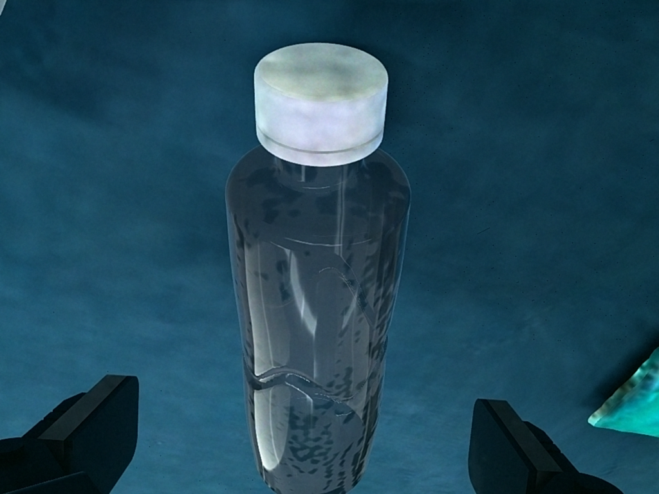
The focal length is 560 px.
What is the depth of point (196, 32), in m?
0.152
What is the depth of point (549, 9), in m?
0.145
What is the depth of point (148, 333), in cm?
24.4
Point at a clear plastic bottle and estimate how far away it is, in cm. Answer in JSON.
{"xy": [316, 356], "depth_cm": 16.2}
